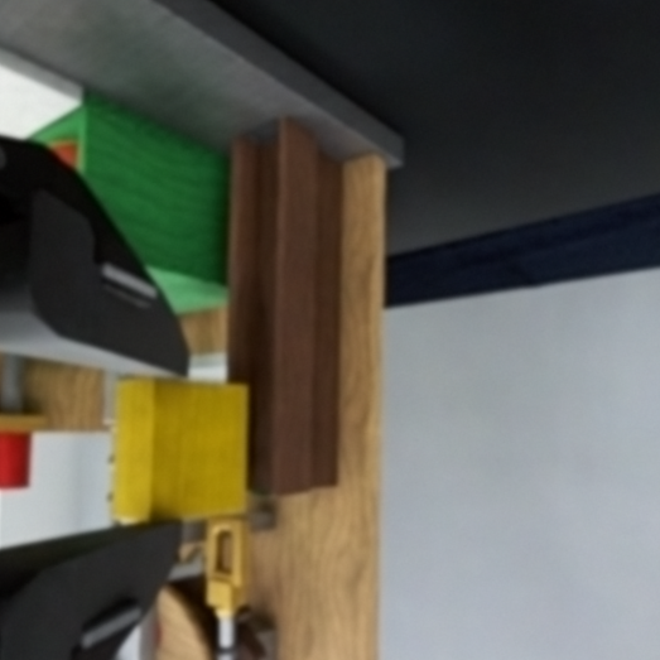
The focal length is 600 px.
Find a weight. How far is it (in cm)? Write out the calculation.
Location: (184, 432)
Edge pixels: (178, 518), (181, 379)
Span in pixels = sqrt((181 - 178)**2 + (518 - 379)**2) = 139 px
Physical span ~ 4.3 cm
Depth = focal length * physical span / span in pixels = 600 * 4.3 / 139 = 18.6 cm
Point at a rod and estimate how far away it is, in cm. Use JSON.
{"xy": [0, 472], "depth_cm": 26.5}
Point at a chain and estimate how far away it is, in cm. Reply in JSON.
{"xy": [227, 587], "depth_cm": 20.8}
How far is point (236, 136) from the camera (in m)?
0.239
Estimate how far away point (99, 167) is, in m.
0.211
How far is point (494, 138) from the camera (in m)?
0.269
